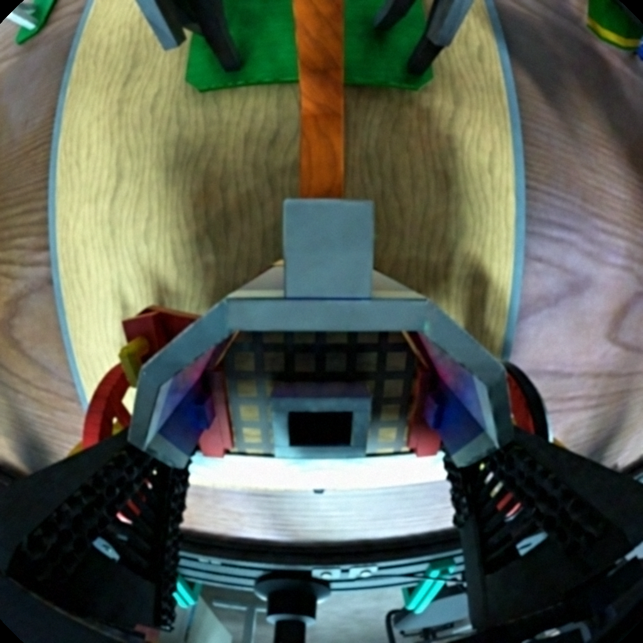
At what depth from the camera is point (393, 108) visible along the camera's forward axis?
107 millimetres

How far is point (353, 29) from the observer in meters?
0.090

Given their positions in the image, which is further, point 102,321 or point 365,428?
point 102,321

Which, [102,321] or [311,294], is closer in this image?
[311,294]

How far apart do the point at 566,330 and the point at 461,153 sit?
125 mm

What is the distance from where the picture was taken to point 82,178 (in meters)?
0.109

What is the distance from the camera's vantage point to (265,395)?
0.090 metres

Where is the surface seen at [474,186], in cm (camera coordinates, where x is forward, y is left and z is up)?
(11.7, -7.0, 6.2)

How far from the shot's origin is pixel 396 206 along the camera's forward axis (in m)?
0.120

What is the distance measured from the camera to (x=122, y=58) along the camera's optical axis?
9.0 centimetres

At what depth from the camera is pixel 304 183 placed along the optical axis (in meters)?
0.078

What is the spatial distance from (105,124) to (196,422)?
0.492 feet

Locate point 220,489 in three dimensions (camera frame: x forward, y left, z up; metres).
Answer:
(0.169, 0.066, -0.110)

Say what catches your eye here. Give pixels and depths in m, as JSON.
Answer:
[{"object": "orange pole", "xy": [328, 119], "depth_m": 0.072}, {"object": "tyre", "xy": [538, 422], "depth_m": 0.079}]

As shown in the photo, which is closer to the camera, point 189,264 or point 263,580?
point 189,264

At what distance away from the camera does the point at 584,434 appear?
172 millimetres

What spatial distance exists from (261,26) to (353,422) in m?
0.167

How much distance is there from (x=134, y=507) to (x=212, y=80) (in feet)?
0.588
